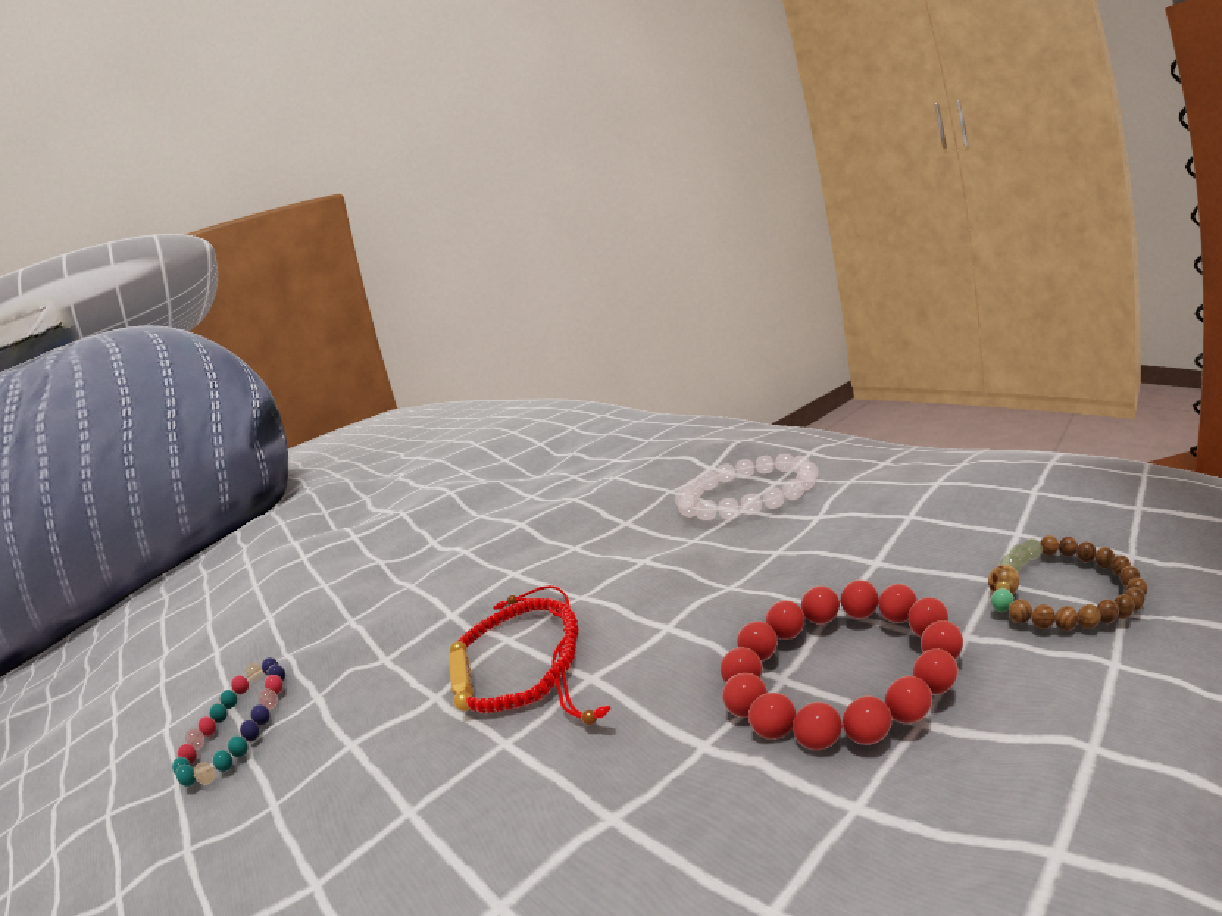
the red bead bracelet seen at (856, 596), width
Approximately 2.9 inches.
Given the multicoloured bead bracelet seen at (275, 687) and the pale pink bead bracelet seen at (690, 506), return the one closer to the camera.
The multicoloured bead bracelet.
how far apart the brown bead bracelet seen at (1006, 580) and the multicoloured bead bracelet seen at (275, 687)
Approximately 11.5 inches.
